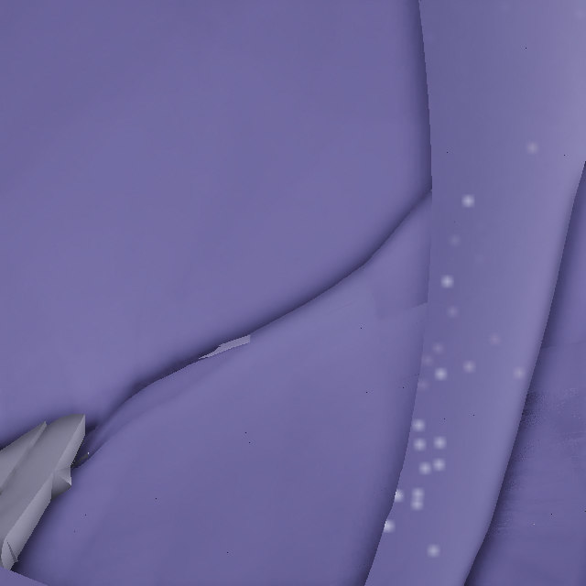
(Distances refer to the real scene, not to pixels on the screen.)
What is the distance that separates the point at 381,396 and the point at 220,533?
0.038ft

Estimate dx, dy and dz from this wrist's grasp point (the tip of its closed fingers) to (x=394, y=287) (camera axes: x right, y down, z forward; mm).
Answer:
(5, -6, -27)

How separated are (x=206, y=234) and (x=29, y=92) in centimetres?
1.6

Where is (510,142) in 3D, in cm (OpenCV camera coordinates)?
(0.9, -0.6, 2.2)

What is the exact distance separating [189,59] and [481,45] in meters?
0.03

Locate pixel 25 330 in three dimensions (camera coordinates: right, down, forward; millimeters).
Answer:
(-19, 3, 39)

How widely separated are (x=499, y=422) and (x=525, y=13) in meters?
0.02

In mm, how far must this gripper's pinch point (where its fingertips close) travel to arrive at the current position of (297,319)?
22

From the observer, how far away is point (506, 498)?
0.076 ft

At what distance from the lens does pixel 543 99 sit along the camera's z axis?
0.03m

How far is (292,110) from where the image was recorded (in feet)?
0.15

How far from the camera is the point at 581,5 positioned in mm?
30

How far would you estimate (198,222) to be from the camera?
0.05 meters

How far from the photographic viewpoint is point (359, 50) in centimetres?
4.3

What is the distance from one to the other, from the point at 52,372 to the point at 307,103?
0.03m

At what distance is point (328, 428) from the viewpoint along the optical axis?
0.107 feet

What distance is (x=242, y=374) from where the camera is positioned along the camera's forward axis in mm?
44

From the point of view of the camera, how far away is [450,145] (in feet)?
0.06

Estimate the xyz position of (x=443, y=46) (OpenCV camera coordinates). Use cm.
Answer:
(0.5, -0.8, 1.7)
